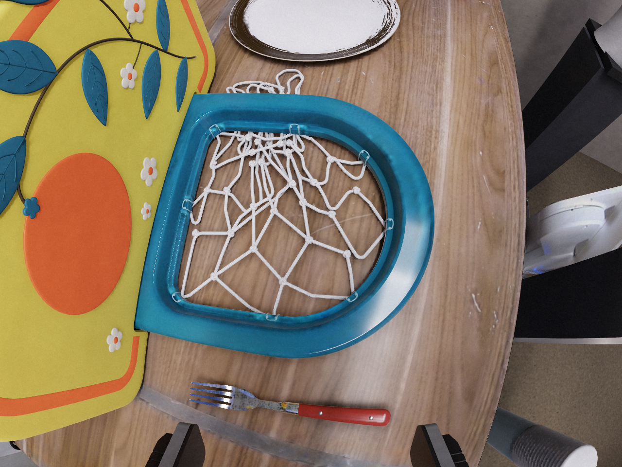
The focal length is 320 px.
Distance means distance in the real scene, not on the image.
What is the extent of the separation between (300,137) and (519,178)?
0.268 metres

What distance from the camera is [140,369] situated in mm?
278

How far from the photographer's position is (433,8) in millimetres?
413

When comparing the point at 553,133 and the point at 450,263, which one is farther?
the point at 553,133

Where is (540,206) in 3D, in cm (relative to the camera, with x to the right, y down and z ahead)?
(104.8, -12.1, 119.6)

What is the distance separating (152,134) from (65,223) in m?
0.132

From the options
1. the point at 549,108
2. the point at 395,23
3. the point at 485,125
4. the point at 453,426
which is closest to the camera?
the point at 453,426

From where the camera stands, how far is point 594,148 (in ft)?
3.864

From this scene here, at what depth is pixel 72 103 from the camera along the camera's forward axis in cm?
15.9

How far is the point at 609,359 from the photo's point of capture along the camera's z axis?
3.175 feet

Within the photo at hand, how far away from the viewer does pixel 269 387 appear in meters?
0.281

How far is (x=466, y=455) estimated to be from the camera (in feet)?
0.808

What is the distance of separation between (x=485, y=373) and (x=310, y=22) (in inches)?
20.07

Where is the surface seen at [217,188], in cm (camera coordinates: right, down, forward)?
(-10.3, -5.0, 34.1)

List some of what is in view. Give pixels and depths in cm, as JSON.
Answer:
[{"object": "red-handled fork", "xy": [325, 412], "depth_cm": 26.2}, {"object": "toy basketball hoop", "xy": [81, 257], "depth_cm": 19.1}]

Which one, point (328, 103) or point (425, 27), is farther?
point (425, 27)

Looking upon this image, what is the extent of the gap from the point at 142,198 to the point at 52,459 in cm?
39.7

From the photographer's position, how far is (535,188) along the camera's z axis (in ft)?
4.009
